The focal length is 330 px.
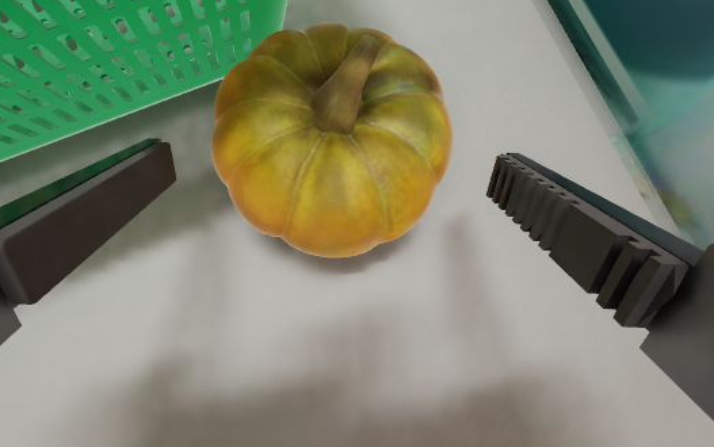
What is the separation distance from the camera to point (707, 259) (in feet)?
0.160

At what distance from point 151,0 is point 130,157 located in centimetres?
4.1

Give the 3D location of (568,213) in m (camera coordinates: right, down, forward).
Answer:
(0.040, -0.002, 0.069)

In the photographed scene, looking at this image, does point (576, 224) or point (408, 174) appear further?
point (408, 174)

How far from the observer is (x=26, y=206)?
49 millimetres

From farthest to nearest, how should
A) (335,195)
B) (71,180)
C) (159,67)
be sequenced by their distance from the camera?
(159,67) → (335,195) → (71,180)

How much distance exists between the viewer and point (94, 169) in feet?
0.213

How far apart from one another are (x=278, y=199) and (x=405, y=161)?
0.036 m

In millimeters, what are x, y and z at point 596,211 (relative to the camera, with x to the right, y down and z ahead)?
(43, -2, 66)

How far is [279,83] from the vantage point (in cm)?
9.0

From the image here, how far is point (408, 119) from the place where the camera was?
9.4 cm

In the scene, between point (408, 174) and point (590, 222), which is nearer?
point (590, 222)

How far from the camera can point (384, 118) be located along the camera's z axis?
0.094 m

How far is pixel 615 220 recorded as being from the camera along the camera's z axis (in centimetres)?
6.3

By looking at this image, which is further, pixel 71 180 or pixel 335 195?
pixel 335 195

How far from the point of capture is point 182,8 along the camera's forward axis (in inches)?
3.45

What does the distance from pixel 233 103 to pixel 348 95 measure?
0.034m

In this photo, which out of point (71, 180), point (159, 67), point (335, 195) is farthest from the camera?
point (159, 67)

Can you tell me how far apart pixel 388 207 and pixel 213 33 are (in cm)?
8.1

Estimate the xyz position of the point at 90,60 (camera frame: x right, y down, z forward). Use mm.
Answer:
(-77, -47, 88)

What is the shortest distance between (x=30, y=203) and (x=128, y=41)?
6.5cm

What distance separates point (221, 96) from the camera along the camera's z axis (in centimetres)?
9.6

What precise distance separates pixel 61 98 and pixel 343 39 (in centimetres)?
9.2
